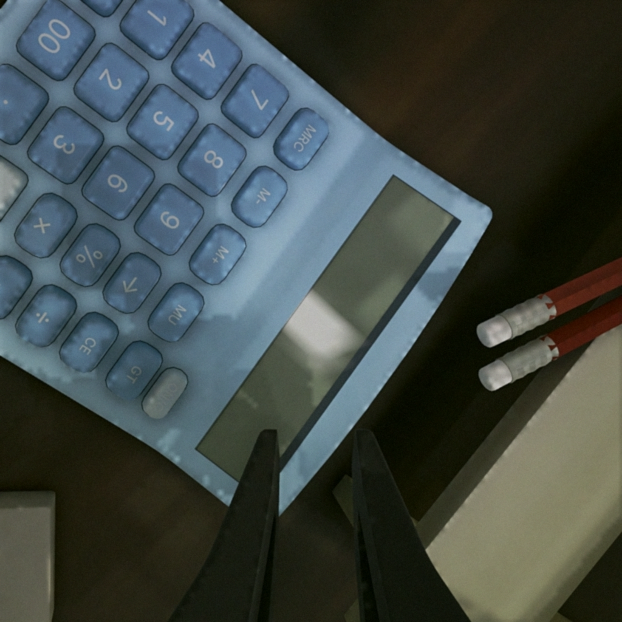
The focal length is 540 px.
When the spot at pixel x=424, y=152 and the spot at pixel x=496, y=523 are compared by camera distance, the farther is the spot at pixel x=424, y=152.
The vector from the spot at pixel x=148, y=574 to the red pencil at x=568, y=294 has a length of 7.0 in.
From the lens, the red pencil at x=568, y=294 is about 5.9 in away.
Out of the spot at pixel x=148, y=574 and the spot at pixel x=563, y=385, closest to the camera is the spot at pixel x=563, y=385.
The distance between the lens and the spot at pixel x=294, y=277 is 6.9 in.
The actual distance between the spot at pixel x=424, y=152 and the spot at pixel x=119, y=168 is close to 4.3 in.
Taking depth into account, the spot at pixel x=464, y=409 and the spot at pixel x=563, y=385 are 2.8 in apart.
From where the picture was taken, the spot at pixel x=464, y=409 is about 9.2 in away.
